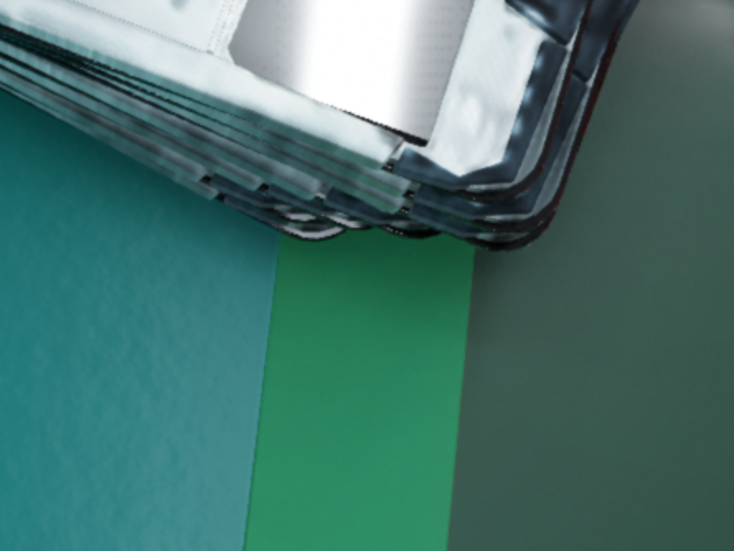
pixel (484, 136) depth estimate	238 mm
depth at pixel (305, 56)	236 mm
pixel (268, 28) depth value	235 mm
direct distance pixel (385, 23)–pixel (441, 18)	8 mm
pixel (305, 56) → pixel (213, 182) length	30 mm
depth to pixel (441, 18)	241 mm
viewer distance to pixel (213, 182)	257 mm
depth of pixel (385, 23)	239 mm
